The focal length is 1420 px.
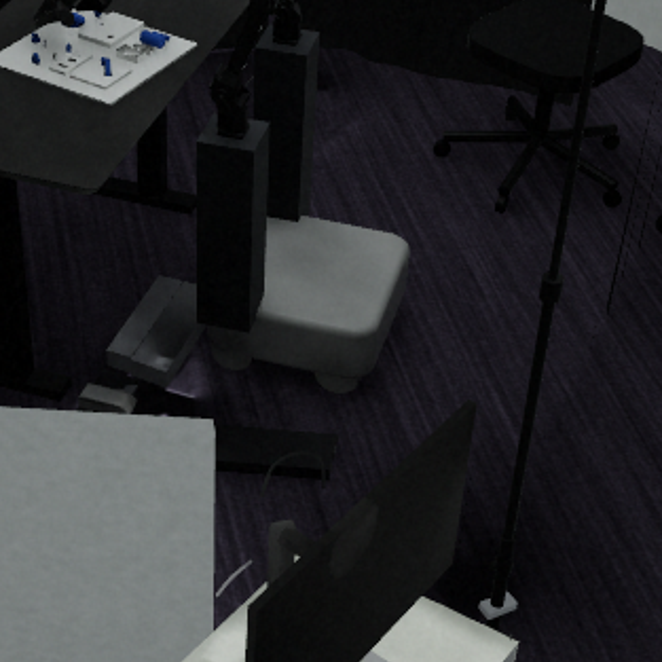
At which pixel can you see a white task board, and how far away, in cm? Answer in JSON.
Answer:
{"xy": [113, 32], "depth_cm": 367.7}

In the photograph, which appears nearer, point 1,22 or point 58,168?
point 58,168

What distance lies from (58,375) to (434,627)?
160.0 cm

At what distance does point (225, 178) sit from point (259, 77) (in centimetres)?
50.3

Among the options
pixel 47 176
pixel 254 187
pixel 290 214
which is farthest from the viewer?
pixel 290 214

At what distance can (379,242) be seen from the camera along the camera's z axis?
395.2 cm

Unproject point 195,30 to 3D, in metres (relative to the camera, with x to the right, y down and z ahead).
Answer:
(-0.358, -0.793, 3.759)

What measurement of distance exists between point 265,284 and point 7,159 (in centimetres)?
83.4

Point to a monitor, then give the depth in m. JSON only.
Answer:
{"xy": [432, 542], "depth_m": 2.266}

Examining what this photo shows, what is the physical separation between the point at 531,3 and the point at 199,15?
1292mm

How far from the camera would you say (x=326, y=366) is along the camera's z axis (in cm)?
371.6

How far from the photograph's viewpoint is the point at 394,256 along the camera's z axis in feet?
12.79

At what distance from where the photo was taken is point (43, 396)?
3.70 m

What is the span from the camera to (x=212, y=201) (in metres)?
3.41

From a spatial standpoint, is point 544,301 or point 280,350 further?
point 280,350

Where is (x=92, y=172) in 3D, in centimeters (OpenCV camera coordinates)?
(-53.7, -35.6, 318.6)

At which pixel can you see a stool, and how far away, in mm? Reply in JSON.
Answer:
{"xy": [561, 30], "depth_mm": 4473}

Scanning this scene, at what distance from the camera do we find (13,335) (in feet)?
11.85

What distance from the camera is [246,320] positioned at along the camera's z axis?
3609 millimetres

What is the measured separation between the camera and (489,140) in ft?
15.38

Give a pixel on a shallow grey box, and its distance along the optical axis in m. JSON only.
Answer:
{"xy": [174, 318], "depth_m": 3.906}
